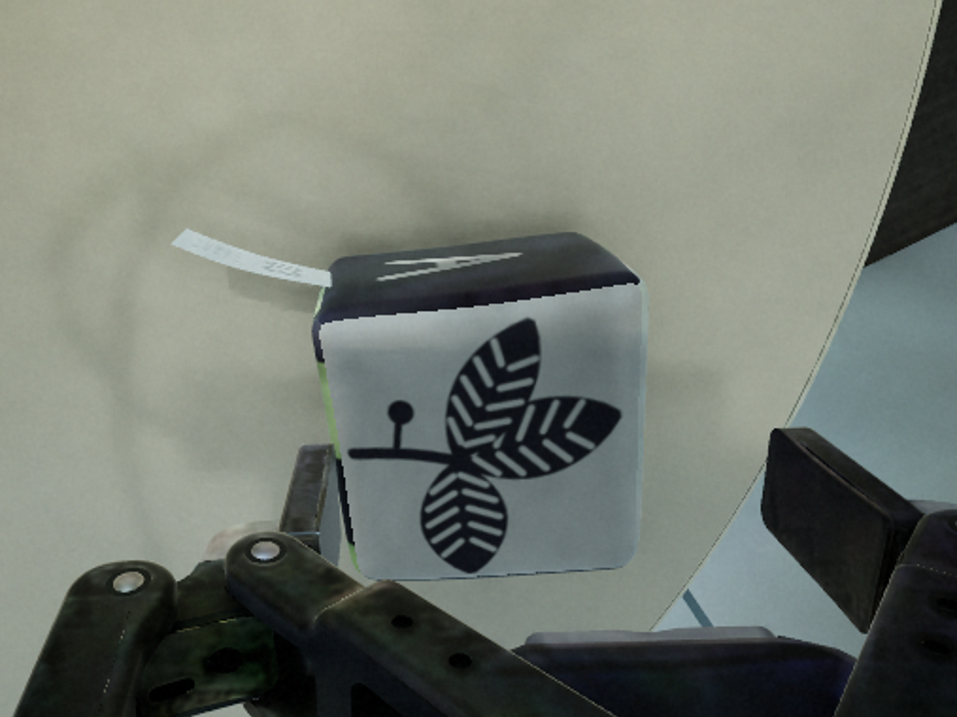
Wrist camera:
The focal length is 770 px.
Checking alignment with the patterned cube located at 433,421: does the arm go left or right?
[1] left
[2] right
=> [1] left
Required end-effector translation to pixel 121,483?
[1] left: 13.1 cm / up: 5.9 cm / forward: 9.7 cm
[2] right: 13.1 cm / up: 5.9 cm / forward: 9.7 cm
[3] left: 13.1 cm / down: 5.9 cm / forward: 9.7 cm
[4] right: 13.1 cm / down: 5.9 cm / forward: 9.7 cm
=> [3] left: 13.1 cm / down: 5.9 cm / forward: 9.7 cm
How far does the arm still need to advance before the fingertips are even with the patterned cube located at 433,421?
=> 1.9 cm.
